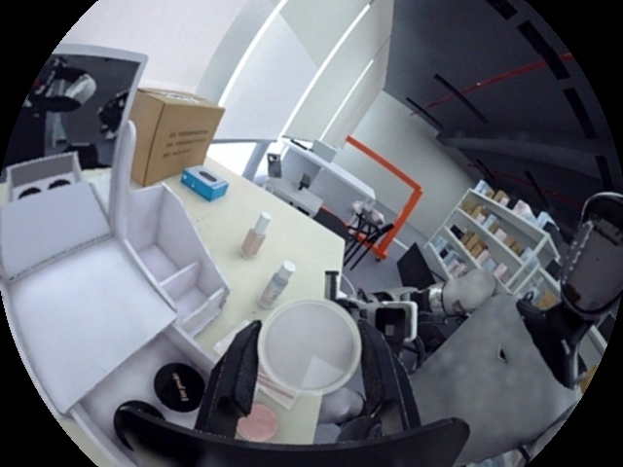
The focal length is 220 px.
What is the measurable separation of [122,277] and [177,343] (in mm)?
89

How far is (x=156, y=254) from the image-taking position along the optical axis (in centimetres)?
31.9

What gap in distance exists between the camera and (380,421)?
31.8 cm

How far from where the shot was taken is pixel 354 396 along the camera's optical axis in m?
0.40

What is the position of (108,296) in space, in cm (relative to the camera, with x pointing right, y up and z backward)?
(-18.8, -5.8, -13.4)

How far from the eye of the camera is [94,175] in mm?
120

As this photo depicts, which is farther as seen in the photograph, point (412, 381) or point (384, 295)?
point (384, 295)

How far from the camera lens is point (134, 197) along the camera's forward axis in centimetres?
23.5

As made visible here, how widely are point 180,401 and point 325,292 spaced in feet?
0.65

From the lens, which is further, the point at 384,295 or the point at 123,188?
the point at 384,295

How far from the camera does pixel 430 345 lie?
148.4 cm

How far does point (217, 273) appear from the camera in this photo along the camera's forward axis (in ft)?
0.96

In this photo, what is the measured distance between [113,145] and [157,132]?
13.32 inches

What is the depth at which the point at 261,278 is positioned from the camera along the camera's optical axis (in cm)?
44.0

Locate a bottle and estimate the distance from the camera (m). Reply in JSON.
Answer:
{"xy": [276, 284], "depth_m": 0.351}

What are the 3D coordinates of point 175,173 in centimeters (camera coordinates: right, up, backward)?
(-40.1, 17.7, -54.2)

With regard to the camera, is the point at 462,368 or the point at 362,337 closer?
the point at 362,337

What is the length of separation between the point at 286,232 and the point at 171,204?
388mm
